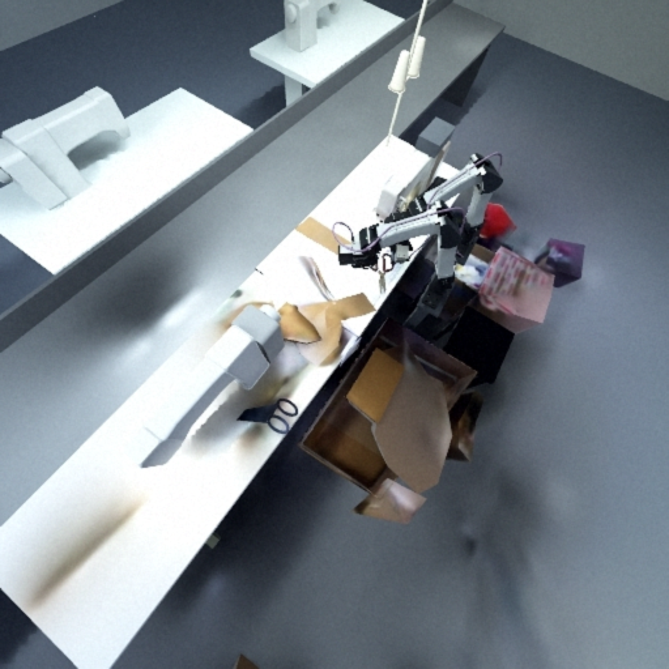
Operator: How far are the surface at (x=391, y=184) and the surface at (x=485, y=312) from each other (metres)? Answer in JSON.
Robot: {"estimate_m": 1.10}
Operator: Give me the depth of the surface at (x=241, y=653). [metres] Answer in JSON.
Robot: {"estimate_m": 1.26}
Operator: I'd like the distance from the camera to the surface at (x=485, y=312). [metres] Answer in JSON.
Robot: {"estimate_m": 1.76}
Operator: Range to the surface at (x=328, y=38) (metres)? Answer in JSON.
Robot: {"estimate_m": 1.93}
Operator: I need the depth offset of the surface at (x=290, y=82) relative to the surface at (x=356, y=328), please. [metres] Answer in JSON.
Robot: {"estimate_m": 0.80}
